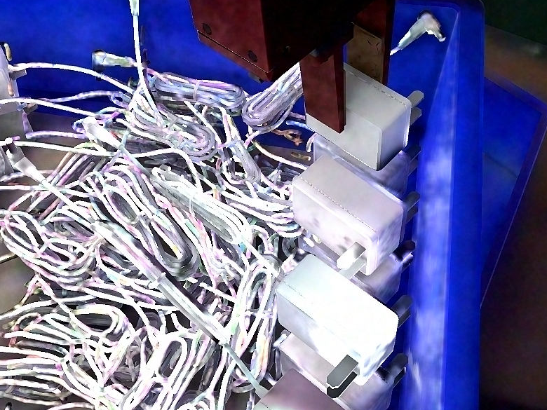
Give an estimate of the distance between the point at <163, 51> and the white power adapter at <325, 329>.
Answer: 22.7cm.
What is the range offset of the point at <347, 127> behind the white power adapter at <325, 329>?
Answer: 5.9cm.
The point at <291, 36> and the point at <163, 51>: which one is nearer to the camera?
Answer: The point at <291, 36>.
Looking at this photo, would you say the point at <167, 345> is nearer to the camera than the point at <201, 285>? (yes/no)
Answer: Yes.
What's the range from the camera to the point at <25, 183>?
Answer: 43.4cm.
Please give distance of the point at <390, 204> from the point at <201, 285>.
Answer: 11.3cm.
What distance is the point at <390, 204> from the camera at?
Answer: 37.5cm.
